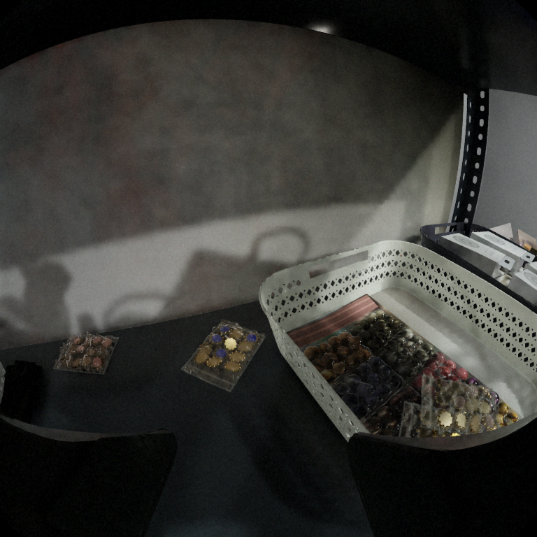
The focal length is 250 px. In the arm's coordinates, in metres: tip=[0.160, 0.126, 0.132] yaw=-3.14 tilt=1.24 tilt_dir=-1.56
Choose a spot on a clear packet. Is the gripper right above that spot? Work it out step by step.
Clear packet: at (475, 408)
Going straight down, the gripper lands at: (265, 482)
Gap right in the picture ≈ 0.170 m
Gap up in the picture ≈ 0.017 m
Picture right, in the arm's axes = (cos(yaw), sin(yaw)) = (cos(-3.14), sin(-3.14)) = (-1.000, -0.002)
Picture up, in the arm's axes = (-sin(yaw), cos(yaw)) = (0.002, -1.000)
Move = gap right × picture right + gap up × picture up = 0.170 × (-1.000, -0.002) + 0.017 × (0.002, -1.000) = (-0.170, -0.017) m
Target = tip + move = (0.160, 0.126) + (-0.170, -0.017) = (-0.010, 0.109) m
Length of the move = √((-0.170)² + (-0.017)²) = 0.171 m
Lined up (within 0.02 m)? 0.171 ≥ 0.02, so no
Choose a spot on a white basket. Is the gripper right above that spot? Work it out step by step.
White basket: at (517, 379)
Going straight down, the gripper lands at: (265, 482)
Gap right in the picture ≈ 0.296 m
Gap up in the picture ≈ 0.042 m
Picture right, in the arm's axes = (cos(yaw), sin(yaw)) = (cos(-3.14), sin(-3.14)) = (-1.000, -0.002)
Picture up, in the arm's axes = (-sin(yaw), cos(yaw)) = (0.002, -1.000)
Move = gap right × picture right + gap up × picture up = 0.296 × (-1.000, -0.002) + 0.042 × (0.002, -1.000) = (-0.296, -0.043) m
Target = tip + move = (0.160, 0.126) + (-0.296, -0.043) = (-0.136, 0.083) m
Length of the move = √((-0.296)² + (-0.043)²) = 0.299 m
Lined up (within 0.02 m)? 0.299 ≥ 0.02, so no
